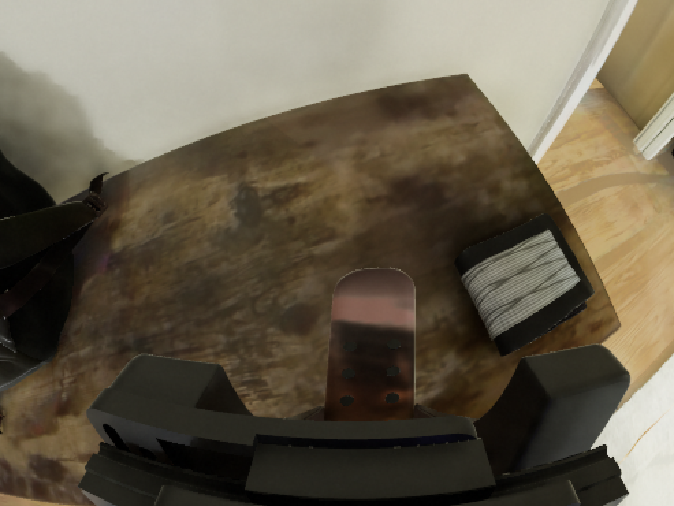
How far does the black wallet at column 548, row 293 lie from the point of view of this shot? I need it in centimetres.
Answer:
21.9 cm.
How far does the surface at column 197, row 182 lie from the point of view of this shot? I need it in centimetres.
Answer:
30.9 cm.
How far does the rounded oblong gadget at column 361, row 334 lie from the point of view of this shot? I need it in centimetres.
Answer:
15.5 cm.
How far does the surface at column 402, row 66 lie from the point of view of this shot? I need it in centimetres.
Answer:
35.5 cm.
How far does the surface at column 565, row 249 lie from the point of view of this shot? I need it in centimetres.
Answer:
24.5 cm.
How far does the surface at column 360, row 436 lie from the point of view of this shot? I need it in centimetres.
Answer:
3.7 cm.
